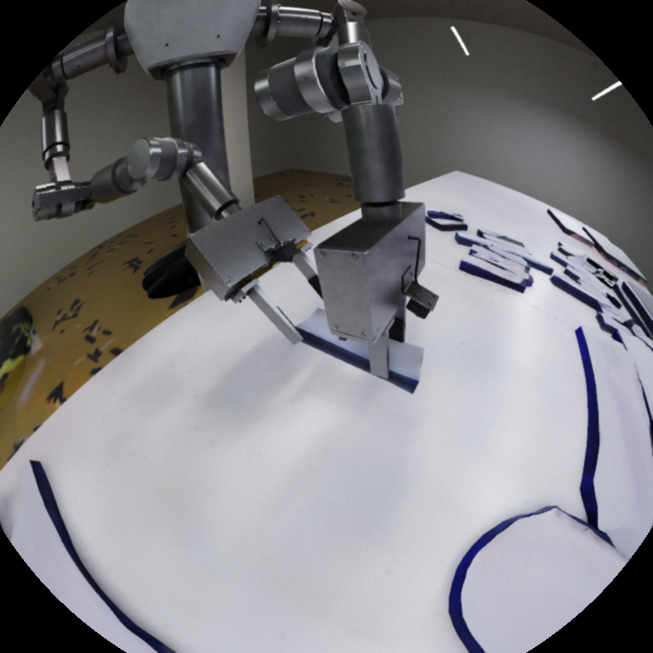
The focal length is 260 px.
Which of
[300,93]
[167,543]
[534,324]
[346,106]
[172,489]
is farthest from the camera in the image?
[534,324]

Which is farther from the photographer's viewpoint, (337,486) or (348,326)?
(337,486)

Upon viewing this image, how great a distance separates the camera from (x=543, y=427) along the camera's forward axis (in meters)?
0.321

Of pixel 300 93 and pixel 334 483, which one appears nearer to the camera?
pixel 300 93

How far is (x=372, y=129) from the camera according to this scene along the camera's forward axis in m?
0.161

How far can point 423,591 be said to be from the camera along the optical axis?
179 mm

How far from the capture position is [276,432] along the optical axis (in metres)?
0.341

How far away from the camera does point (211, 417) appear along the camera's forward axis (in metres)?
0.352

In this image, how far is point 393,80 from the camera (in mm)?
228

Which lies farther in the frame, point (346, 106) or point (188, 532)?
point (346, 106)

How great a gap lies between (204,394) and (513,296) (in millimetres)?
754

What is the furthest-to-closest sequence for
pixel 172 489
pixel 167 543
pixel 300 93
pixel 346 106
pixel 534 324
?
pixel 534 324, pixel 346 106, pixel 172 489, pixel 167 543, pixel 300 93

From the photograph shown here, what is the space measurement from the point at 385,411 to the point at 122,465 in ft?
1.359

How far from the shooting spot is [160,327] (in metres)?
0.486

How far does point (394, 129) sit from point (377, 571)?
1.441 ft

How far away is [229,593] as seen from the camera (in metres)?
0.176

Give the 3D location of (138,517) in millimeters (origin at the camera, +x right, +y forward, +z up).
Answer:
(-254, 224, -257)

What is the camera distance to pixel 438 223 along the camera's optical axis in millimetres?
864

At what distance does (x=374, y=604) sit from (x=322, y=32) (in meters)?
1.109

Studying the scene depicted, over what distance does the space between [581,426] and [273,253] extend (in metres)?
0.615

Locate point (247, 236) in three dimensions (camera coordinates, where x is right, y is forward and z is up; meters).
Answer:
(-0.100, 0.312, 0.114)

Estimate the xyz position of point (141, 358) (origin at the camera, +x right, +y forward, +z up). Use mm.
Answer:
(-361, 425, -62)

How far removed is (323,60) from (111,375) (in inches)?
22.66
